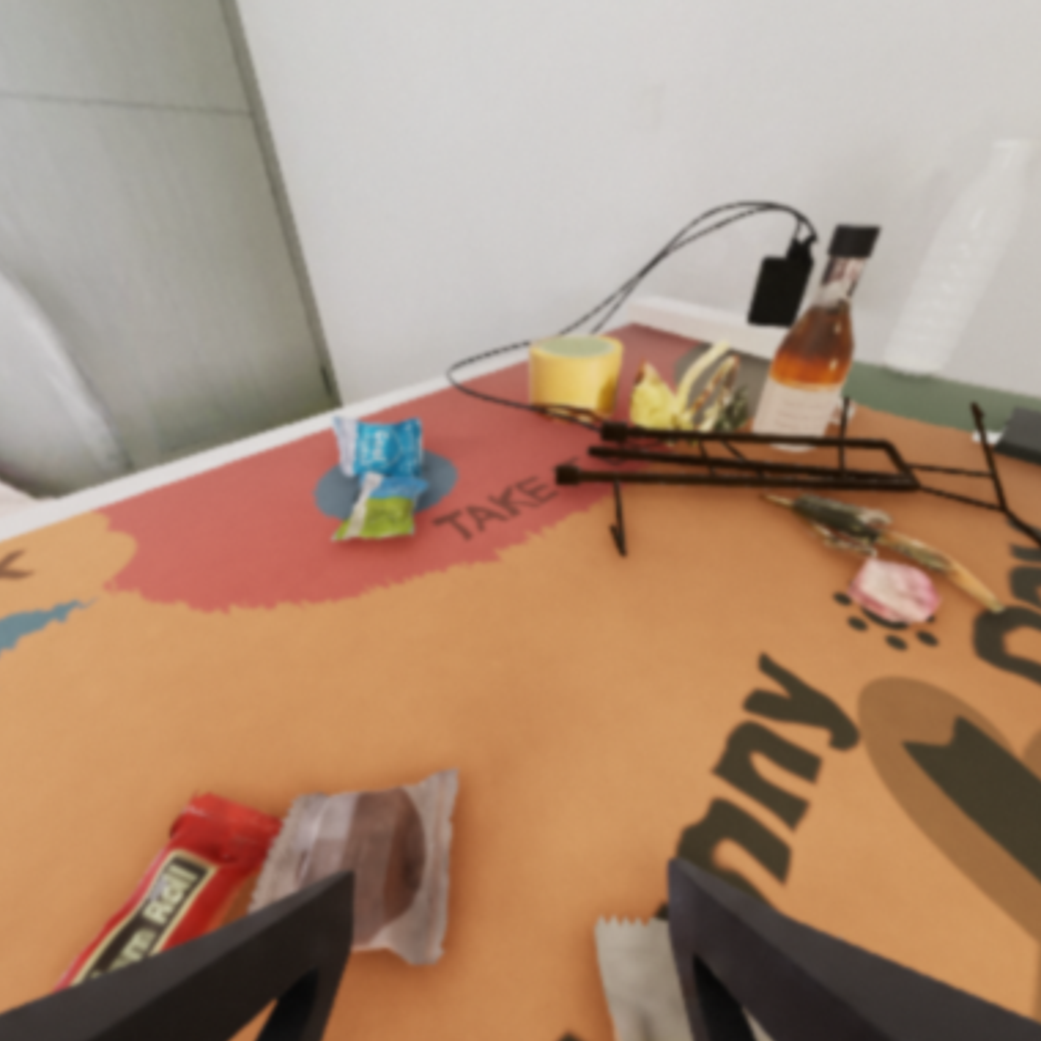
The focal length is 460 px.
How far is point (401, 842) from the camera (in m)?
0.128
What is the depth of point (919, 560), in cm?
24.0
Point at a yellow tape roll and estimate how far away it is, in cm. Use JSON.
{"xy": [579, 360], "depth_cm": 34.6}
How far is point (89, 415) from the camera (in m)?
0.608
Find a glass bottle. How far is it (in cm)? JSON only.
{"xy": [828, 346], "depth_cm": 29.8}
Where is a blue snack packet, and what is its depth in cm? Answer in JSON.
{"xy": [401, 439], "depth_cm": 30.7}
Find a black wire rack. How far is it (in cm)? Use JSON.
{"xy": [836, 478], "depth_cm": 29.7}
